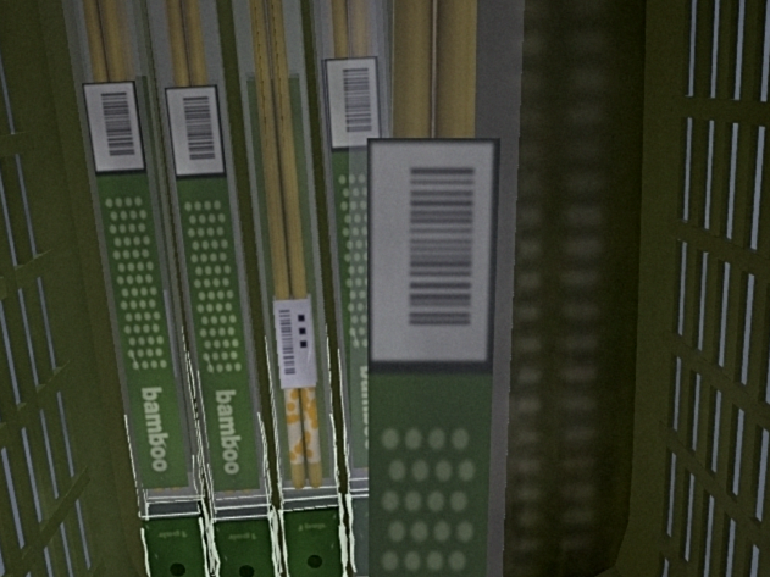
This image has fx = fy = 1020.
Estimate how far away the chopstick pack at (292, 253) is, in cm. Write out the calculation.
Real size ≈ 2.4 cm
Endpoints: (257, 256), (319, 251)
Size in the image = √((319 − 257)² + (256 − 251)²) = 62 px
Depth = focal length × real size ÷ size in the image = 1020 × 2.4 ÷ 62 = 39.5 cm
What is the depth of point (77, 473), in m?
0.405
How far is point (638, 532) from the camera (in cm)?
44.5
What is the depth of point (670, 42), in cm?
36.4
